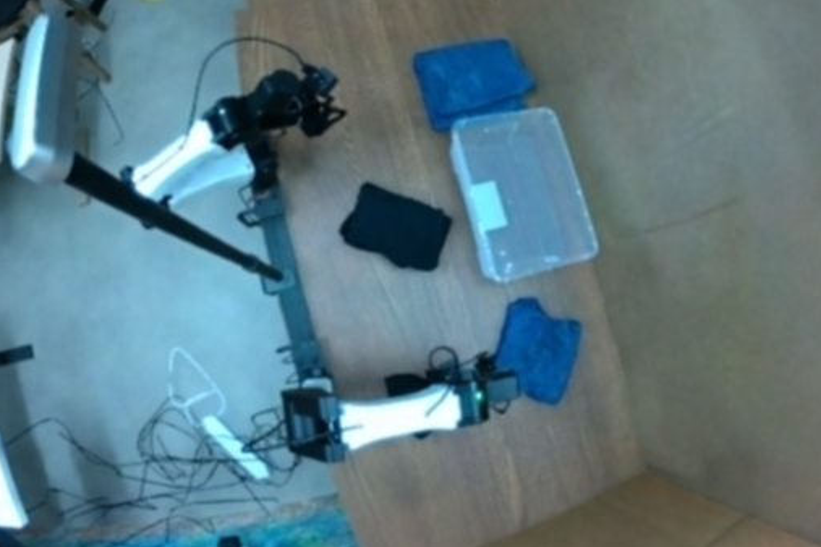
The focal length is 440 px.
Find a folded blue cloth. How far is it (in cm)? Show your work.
Pixel: (536, 364)
Edge pixels: (526, 392), (546, 313)
Span in pixels = sqrt((546 - 526)**2 + (392 - 313)**2) = 81 px
Real span ~ 20.3 cm
Distance = focal length * real span / span in pixels = 440 * 20.3 / 81 = 110.3 cm
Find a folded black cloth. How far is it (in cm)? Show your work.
Pixel: (382, 228)
Edge pixels: (353, 222), (441, 240)
Span in pixels = sqrt((441 - 353)**2 + (240 - 222)**2) = 90 px
Real span ~ 20.8 cm
Distance = focal length * real span / span in pixels = 440 * 20.8 / 90 = 101.7 cm
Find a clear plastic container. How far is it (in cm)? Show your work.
Pixel: (499, 183)
Edge pixels: (498, 113), (543, 269)
Span in pixels = sqrt((543 - 498)**2 + (269 - 113)**2) = 162 px
Real span ~ 39.0 cm
Distance = focal length * real span / span in pixels = 440 * 39.0 / 162 = 105.9 cm
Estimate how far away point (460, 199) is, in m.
1.117
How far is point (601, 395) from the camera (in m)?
1.106
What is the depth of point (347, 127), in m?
1.091
